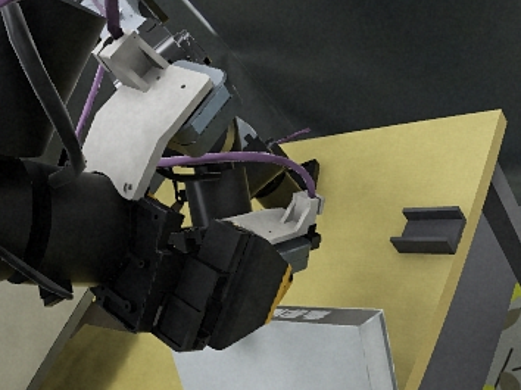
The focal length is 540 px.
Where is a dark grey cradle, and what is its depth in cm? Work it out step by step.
Pixel: (436, 236)
Endpoints: (428, 207), (428, 254)
Apparent span = 254 - 207 = 47 px
Real span ≈ 5.7 cm
Depth = focal length * real span / apparent span = 540 * 5.7 / 47 = 65.5 cm
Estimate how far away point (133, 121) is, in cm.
25.3
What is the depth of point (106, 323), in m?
0.850
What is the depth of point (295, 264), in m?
0.421
